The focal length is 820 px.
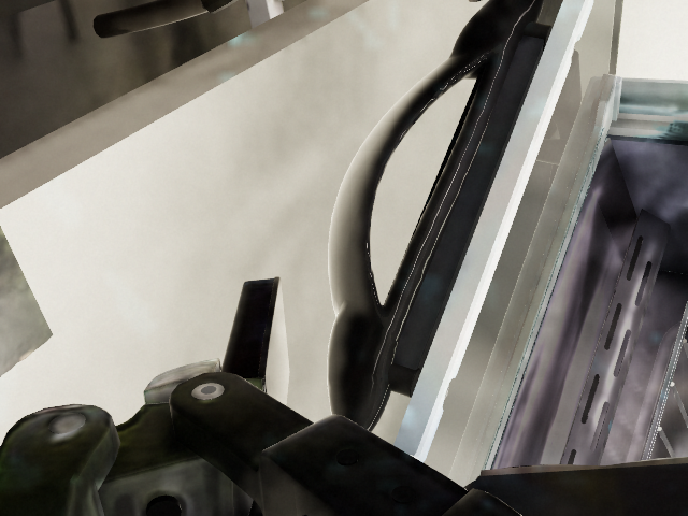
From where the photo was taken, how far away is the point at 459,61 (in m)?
0.218

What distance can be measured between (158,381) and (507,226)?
0.347 feet

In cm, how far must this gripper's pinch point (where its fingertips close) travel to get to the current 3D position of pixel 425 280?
2.9

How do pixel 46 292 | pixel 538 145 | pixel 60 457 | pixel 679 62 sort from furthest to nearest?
pixel 679 62 > pixel 538 145 > pixel 46 292 > pixel 60 457

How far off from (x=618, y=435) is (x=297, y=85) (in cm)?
29.5

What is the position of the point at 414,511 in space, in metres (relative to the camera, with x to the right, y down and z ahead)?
(0.007, 0.026, 0.084)

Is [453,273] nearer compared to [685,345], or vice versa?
[453,273]

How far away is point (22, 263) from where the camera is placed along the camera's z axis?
18.1cm

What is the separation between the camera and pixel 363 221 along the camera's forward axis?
0.662 ft

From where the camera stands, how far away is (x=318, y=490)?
3.48 inches

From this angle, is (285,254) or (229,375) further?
(285,254)

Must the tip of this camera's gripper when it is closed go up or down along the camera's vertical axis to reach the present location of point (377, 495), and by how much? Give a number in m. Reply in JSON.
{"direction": "down", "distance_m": 0.020}

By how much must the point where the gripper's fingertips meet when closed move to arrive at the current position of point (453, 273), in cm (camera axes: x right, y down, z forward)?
(-0.4, -0.1, 2.6)

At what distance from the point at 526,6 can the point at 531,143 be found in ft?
0.142

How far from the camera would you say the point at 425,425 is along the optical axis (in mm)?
182

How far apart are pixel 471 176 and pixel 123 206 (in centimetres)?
8.7

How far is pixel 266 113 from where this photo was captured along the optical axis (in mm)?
239

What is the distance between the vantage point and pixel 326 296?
0.281 m

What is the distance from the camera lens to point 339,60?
264mm

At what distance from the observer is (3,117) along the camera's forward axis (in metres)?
1.006

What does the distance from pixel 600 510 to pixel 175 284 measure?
0.491 feet

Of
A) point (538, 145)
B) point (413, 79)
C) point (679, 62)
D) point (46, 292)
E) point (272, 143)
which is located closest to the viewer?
point (46, 292)

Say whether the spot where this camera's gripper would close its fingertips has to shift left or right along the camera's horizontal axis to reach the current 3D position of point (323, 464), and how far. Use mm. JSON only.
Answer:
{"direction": "left", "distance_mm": 33}

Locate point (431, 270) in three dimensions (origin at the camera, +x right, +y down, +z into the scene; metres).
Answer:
(0.021, 0.003, 0.200)

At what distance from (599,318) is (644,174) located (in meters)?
0.086

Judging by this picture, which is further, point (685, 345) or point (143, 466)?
point (685, 345)

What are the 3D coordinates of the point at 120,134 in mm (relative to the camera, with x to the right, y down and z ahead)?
(-54, -30, 201)
